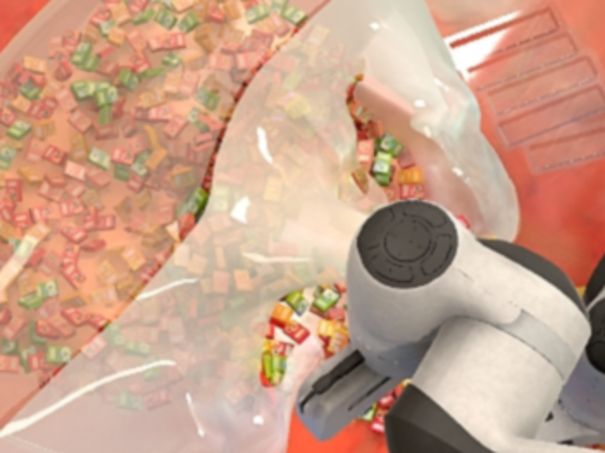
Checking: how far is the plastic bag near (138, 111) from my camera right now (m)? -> 1.79 m.
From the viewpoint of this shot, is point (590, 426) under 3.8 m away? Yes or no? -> Yes.
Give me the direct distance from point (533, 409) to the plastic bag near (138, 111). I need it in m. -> 0.70 m.
